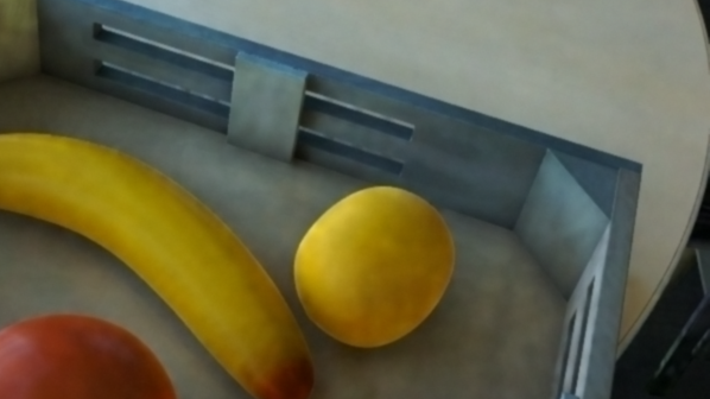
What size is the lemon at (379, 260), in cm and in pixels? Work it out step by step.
True size ≈ 5.9 cm
Edge pixels: (316, 324), (433, 207)
Size in pixels = √((433 − 316)² + (324 − 207)²) = 165 px
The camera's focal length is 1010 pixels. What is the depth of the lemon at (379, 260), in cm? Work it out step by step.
Distance = focal length × true size / size in pixels = 1010 × 5.9 / 165 = 36.1 cm
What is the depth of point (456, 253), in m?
0.418
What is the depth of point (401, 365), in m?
0.376
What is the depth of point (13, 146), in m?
0.387
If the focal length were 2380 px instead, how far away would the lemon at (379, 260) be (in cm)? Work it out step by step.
Distance = focal length × true size / size in pixels = 2380 × 5.9 / 165 = 85.1 cm
